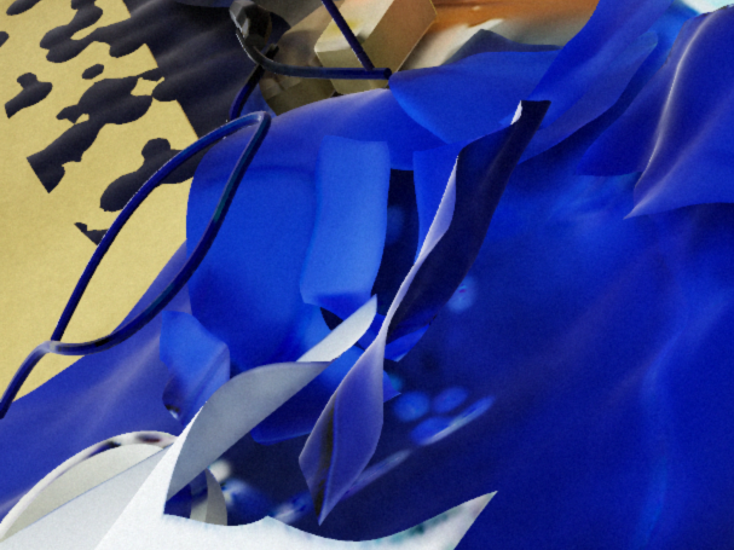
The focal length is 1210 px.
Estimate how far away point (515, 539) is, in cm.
28.2
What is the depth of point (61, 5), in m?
0.78
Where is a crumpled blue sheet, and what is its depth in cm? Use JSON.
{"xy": [443, 173], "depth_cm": 38.2}
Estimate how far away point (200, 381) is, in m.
0.36
